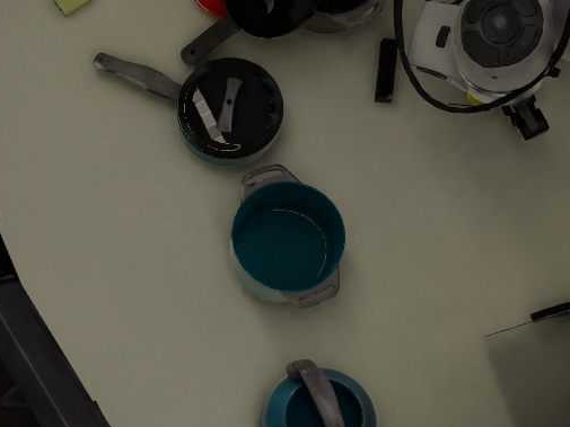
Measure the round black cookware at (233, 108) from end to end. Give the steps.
Actual size ≈ 11.1 cm
Opposite edges: (177, 108), (283, 108)
Size in pixels = 283 − 177 = 106 px
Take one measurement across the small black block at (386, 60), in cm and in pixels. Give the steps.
Actual size ≈ 7.1 cm
Opposite edges: (383, 102), (389, 38)
Size in pixels = √((389 − 383)² + (102 − 38)²) = 64 px
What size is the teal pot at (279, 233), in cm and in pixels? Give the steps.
Actual size ≈ 12.7 cm
Opposite edges: (280, 301), (295, 177)
Size in pixels = √((295 − 280)² + (301 − 177)²) = 125 px
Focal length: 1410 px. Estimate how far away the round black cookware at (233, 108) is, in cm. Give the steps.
Depth = focal length × actual size ÷ size in pixels = 1410 × 11.1 ÷ 106 = 147.7 cm
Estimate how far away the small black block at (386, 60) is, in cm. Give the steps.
Depth = focal length × actual size ÷ size in pixels = 1410 × 7.1 ÷ 64 = 156.4 cm
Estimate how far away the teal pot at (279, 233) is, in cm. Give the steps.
Depth = focal length × actual size ÷ size in pixels = 1410 × 12.7 ÷ 125 = 143.3 cm
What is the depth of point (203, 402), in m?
1.446
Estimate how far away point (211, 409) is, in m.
1.444
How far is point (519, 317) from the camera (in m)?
1.475
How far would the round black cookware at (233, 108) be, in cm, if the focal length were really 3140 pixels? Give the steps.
Depth = focal length × actual size ÷ size in pixels = 3140 × 11.1 ÷ 106 = 328.8 cm
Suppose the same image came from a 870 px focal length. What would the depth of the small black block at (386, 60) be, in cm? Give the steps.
Depth = focal length × actual size ÷ size in pixels = 870 × 7.1 ÷ 64 = 96.5 cm
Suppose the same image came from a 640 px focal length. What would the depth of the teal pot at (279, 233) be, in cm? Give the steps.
Depth = focal length × actual size ÷ size in pixels = 640 × 12.7 ÷ 125 = 65.0 cm
